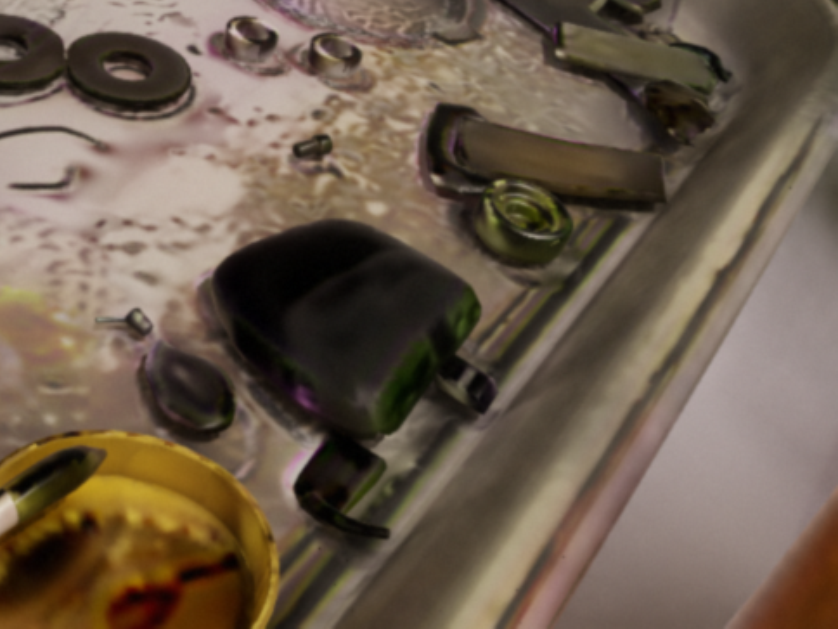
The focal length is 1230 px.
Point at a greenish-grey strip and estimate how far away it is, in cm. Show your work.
Pixel: (593, 56)
Edges: (554, 40), (718, 77)
Size in pixels = sqrt((718 - 554)**2 + (77 - 40)**2) = 168 px
Actual size ~ 3.6 cm
Distance = focal length * actual size / size in pixels = 1230 * 3.6 / 168 = 26.4 cm
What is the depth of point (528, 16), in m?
0.280
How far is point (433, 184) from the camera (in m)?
0.221
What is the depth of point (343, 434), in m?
0.172
